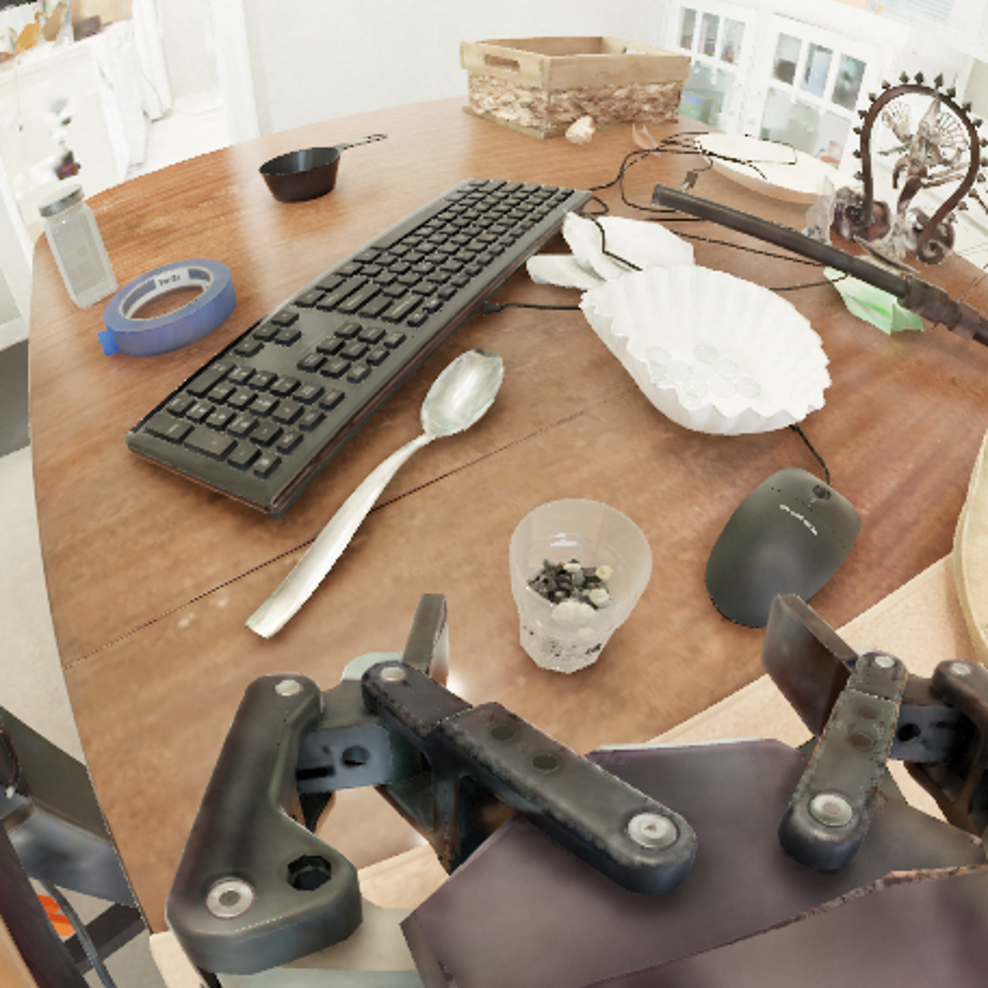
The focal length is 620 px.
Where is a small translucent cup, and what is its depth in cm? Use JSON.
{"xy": [579, 523], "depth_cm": 24.9}
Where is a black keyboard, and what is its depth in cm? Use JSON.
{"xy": [310, 349], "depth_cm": 37.6}
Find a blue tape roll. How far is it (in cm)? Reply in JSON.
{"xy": [137, 345], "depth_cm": 39.6}
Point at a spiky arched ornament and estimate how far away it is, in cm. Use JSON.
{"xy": [930, 144], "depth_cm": 38.0}
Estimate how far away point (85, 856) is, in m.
0.39
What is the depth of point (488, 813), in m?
0.09
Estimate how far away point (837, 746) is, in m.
0.08
